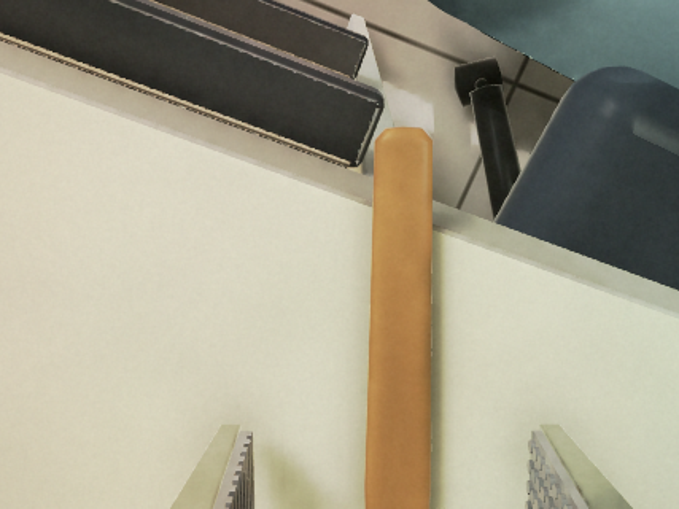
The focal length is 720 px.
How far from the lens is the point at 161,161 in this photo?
0.520 feet

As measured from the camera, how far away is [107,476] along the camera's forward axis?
0.190m

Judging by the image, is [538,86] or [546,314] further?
[538,86]

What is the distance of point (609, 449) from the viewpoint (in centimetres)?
18.5

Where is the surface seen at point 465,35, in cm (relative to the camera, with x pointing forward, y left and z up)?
(86.2, -15.1, 26.2)

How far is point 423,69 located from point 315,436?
752mm

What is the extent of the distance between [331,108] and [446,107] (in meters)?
0.738

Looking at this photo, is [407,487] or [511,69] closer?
[407,487]

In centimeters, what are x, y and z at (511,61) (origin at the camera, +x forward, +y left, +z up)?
(87.2, -20.8, 23.5)

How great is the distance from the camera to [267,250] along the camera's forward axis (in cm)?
16.6

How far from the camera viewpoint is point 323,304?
0.561ft

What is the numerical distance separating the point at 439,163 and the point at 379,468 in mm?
769

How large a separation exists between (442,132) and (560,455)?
0.783 m

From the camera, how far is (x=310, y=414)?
0.182m

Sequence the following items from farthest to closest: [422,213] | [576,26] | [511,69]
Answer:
[511,69] > [576,26] > [422,213]

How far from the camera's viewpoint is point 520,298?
0.170m

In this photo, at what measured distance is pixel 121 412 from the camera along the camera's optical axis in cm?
18.3

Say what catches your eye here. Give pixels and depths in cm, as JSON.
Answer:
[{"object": "wooden brush", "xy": [399, 388], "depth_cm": 17.2}]
